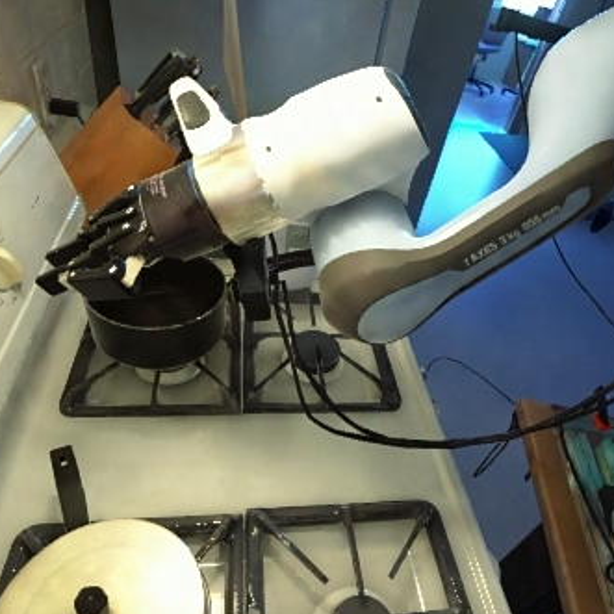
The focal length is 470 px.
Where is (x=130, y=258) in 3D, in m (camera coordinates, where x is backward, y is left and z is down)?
(-0.402, 0.145, -0.039)

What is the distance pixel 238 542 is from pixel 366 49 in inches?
51.95

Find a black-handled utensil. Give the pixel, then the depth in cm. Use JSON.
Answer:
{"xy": [169, 76], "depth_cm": 79.4}

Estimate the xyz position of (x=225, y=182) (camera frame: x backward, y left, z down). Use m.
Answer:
(-0.369, 0.061, -0.093)

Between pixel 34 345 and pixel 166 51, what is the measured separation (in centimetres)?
99.7

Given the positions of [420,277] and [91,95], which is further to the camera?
[91,95]

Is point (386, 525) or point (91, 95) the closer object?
point (386, 525)

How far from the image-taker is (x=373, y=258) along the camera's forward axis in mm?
364

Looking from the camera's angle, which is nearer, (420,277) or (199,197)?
(420,277)

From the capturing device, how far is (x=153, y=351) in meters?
0.605

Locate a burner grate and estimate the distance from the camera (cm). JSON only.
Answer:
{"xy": [251, 344], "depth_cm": 73.1}

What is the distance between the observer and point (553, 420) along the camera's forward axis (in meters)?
0.435

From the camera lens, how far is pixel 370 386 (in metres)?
0.739

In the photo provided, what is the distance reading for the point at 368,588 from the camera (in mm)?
505

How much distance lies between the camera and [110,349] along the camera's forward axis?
24.34 inches

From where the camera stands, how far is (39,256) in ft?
1.950

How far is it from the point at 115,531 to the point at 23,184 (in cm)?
43.2

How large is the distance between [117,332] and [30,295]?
0.327ft

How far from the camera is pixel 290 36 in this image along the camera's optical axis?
4.355ft
